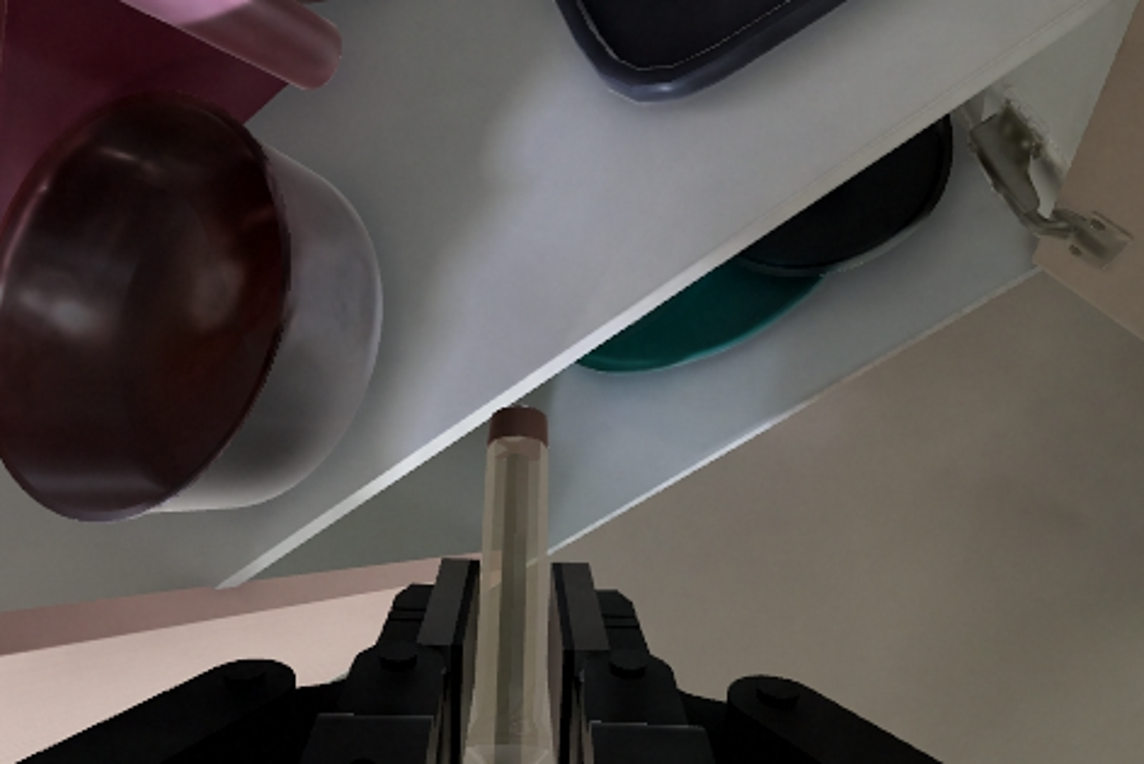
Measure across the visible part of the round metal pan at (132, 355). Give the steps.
Physical span: about 15.2 cm
Edge pixels: (179, 92), (179, 511)
Span in pixels = 511 - 92 = 419 px
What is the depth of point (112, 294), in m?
0.389
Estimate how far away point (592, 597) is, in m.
0.136
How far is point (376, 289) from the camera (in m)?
0.329
